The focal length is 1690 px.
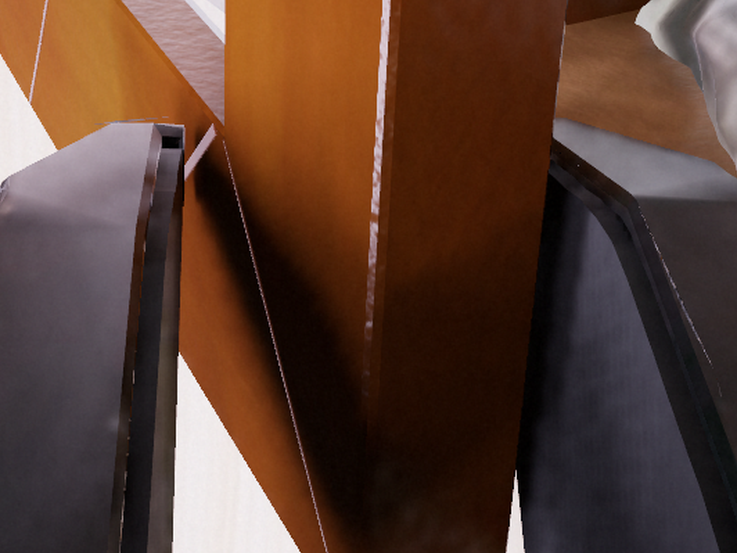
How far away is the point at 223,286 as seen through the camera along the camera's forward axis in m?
0.106

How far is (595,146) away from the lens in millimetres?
95

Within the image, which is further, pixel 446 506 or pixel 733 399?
pixel 446 506

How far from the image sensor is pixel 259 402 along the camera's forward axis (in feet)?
0.339

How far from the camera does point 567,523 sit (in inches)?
3.38

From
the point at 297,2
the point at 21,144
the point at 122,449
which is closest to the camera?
the point at 122,449

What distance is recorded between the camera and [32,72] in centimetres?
15.0

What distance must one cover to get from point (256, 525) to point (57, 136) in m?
0.201

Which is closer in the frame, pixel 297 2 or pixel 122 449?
pixel 122 449

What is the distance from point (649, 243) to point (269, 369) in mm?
31

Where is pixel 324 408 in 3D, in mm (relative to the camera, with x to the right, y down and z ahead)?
(-2, 7, 92)

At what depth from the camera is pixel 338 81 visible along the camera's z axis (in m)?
0.083

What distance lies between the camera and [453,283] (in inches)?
3.35

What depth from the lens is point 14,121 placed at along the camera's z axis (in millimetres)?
408

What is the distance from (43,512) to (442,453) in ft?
0.108

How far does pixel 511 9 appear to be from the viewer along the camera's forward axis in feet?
0.257

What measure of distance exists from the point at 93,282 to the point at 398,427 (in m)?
0.022

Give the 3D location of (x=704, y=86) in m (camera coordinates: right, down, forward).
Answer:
(0.027, -0.015, 0.139)

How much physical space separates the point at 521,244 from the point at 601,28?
7.8 cm

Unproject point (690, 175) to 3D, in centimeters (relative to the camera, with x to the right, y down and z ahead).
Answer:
(1.6, -0.5, 8.6)

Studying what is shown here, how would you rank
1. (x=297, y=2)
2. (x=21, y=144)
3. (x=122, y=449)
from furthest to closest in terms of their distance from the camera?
(x=21, y=144) > (x=297, y=2) > (x=122, y=449)

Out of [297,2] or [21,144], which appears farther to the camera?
[21,144]

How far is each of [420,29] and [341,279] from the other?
0.051 feet
